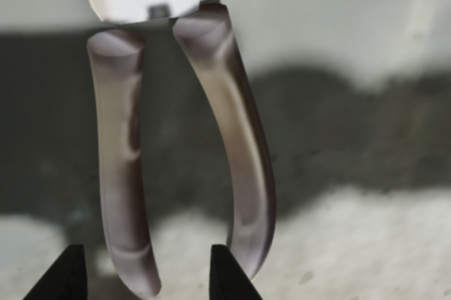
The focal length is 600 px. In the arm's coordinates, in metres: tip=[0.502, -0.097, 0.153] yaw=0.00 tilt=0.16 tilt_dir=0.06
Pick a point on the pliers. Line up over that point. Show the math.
Pliers: at (249, 153)
Where the gripper would land: (118, 110)
Gap right in the image ≈ 0.044 m
Gap up in the image ≈ -0.022 m
Image right, in the arm's axes = (cos(yaw), sin(yaw)) = (cos(0.00), sin(0.00)) = (1.000, 0.000)
Image up, in the arm's axes = (-sin(yaw), cos(yaw)) = (0.000, 1.000)
Move = gap right · image right + gap up · image up = 0.044 · (1.000, 0.000) + (-0.022) · (0.000, 1.000) = (0.044, -0.022) m
Goal = tip + move = (0.502, -0.097) + (0.044, -0.022) = (0.546, -0.119) m
Distance to move = √(0.044² + (-0.022)²) = 0.049 m
Lined up to begin with (within 0.02 m)? 0.049 ≥ 0.02, so no
